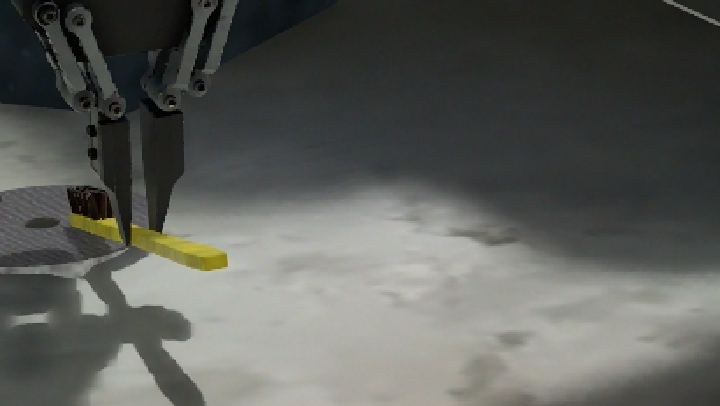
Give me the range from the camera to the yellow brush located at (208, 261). about 141 cm
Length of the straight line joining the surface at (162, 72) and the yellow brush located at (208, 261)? about 11 cm
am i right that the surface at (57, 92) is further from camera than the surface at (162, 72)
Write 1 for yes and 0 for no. 1
